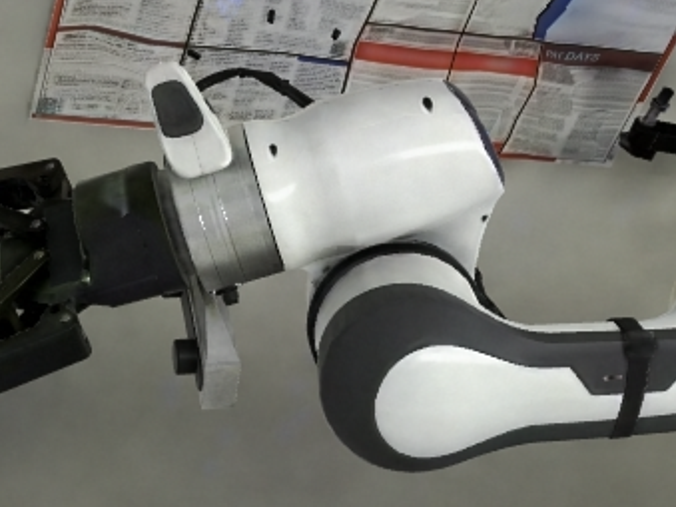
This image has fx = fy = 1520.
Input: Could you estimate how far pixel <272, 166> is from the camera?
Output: About 0.82 m.
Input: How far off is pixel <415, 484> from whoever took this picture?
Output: Somewhere near 2.13 m.
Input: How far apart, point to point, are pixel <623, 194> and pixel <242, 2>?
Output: Somewhere around 0.58 m.
